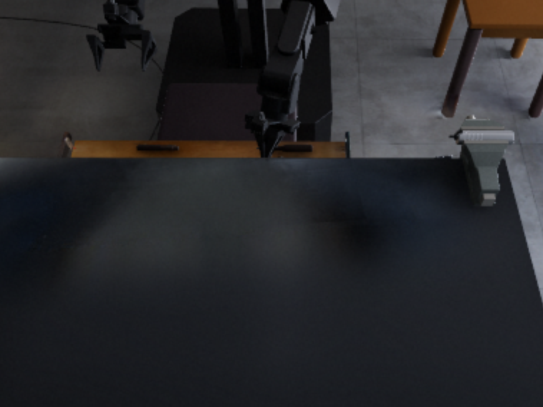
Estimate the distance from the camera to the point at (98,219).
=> 0.97m
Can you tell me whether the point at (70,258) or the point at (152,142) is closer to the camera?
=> The point at (70,258)
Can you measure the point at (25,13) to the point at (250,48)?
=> 1.22m
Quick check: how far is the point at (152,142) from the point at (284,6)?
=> 0.42m
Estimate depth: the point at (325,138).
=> 1.93m
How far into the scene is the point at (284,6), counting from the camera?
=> 1.15m
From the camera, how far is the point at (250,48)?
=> 2.01m
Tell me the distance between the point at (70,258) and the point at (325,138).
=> 1.17m
